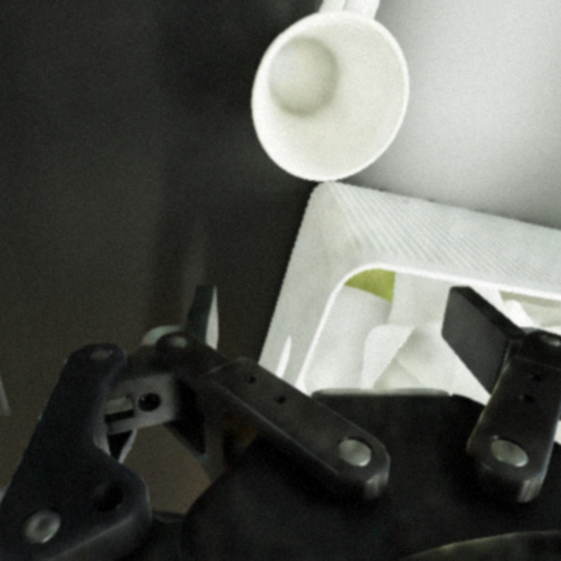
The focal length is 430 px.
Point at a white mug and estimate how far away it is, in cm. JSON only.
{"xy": [353, 111], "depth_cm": 28.4}
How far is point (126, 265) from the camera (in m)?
0.394
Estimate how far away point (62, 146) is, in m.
0.334
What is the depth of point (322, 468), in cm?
7.2
